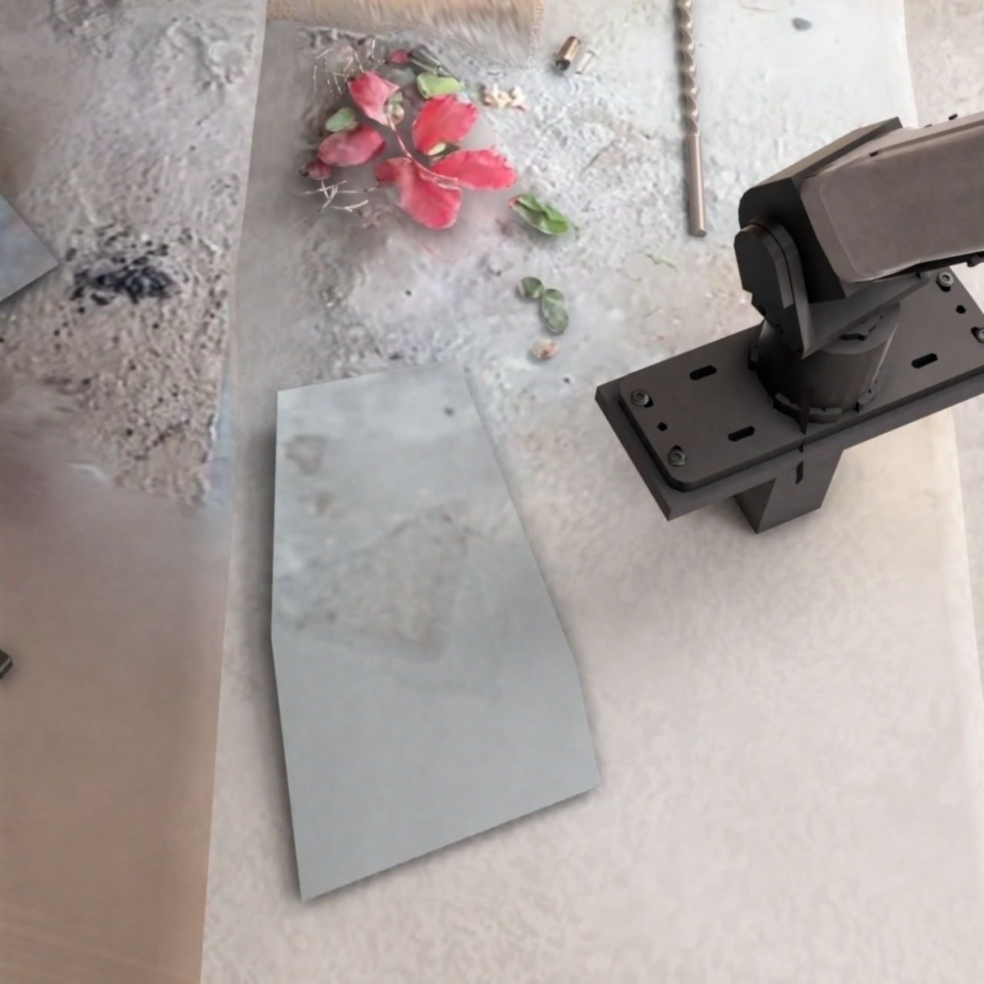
To pick up the grey sheet @ (379, 740), how wide is it across?
A. 0.15 m
B. 0.26 m
C. 0.45 m
D. 0.78 m
A
For this image, determine the depth of the red flower @ (347, 145).
A. 1.33 m
B. 2.18 m
A
